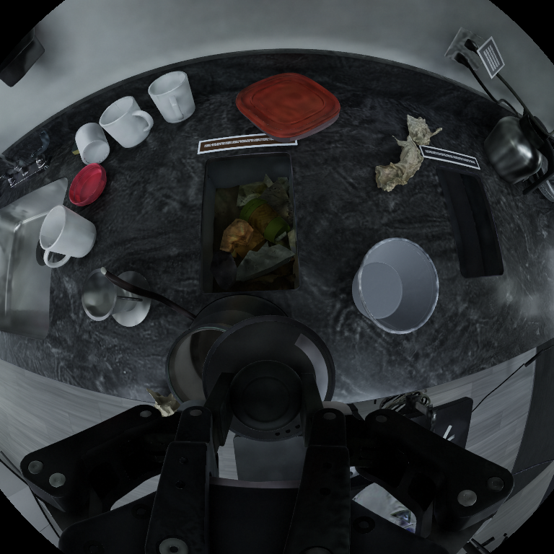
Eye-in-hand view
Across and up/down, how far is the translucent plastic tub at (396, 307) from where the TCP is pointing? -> Right 18.7 centimeters, up 0.6 centimeters
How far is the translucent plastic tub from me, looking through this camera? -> 33.3 centimeters
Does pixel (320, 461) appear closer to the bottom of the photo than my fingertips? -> Yes
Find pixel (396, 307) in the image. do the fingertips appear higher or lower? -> Lower
